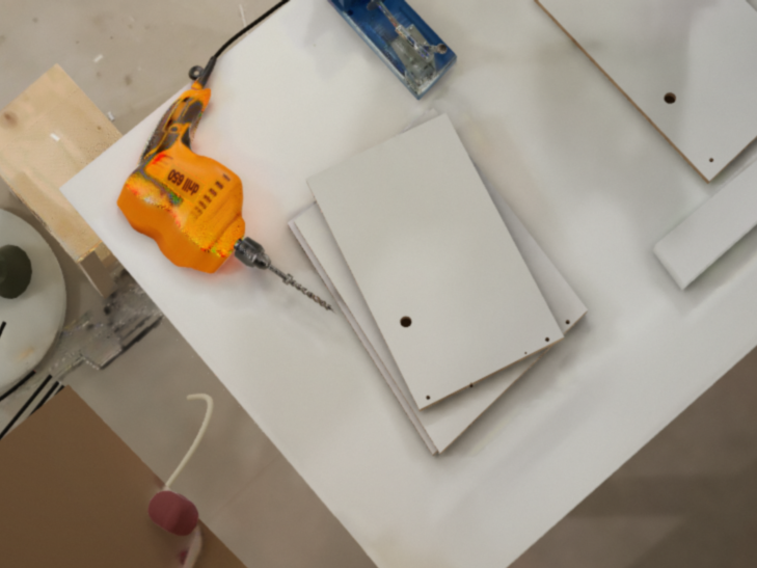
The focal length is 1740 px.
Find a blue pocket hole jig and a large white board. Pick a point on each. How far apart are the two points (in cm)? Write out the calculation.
Blue pocket hole jig: pixel (418, 71), depth ≈ 264.5 cm
Large white board: pixel (459, 330), depth ≈ 251.0 cm
Gap in the image plane ≈ 39.6 cm
Depth gap = 264.5 - 251.0 = 13.5 cm
Straight-line distance = √(gap in the image plane² + depth gap²) = √(39.6² + 13.5²) = 41.8 cm
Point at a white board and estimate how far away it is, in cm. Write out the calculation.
Location: (721, 223)
Edges: (719, 191), (751, 229)
Apparent size = √((751 - 719)² + (229 - 191)²) = 50 px
True size ≈ 7.2 cm
Depth = focal length · true size / apparent size = 1740 · 7.2 / 50 = 250.6 cm
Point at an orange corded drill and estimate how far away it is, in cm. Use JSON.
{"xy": [162, 198], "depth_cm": 260.5}
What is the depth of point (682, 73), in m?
2.611
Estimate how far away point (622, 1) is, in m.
2.651
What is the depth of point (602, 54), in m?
2.632
